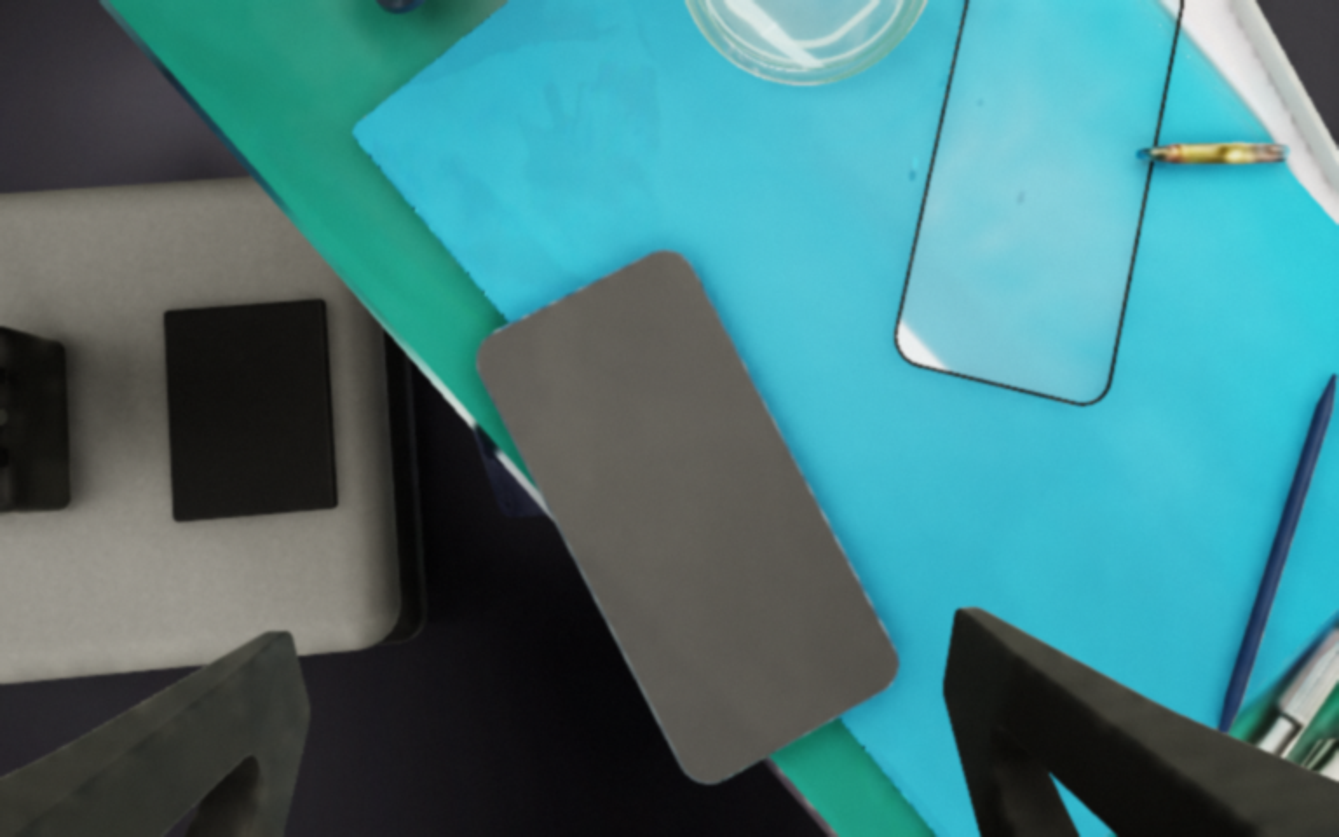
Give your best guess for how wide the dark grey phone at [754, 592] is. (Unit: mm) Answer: 74
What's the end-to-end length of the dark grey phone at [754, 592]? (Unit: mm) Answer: 150
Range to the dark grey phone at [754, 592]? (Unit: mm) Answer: 269
